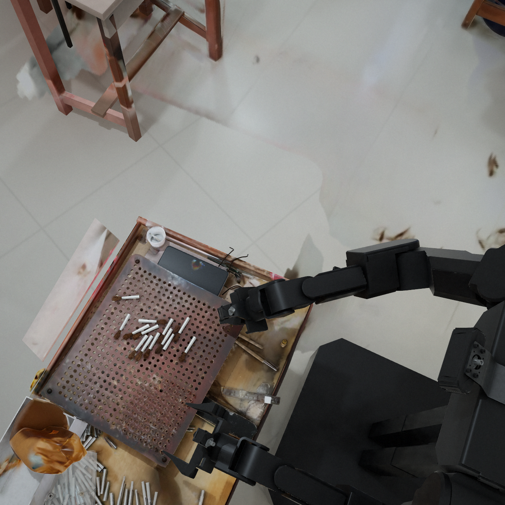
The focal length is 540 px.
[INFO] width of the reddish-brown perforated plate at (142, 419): 0.33 m.
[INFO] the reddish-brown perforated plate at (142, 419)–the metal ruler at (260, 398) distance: 0.28 m.
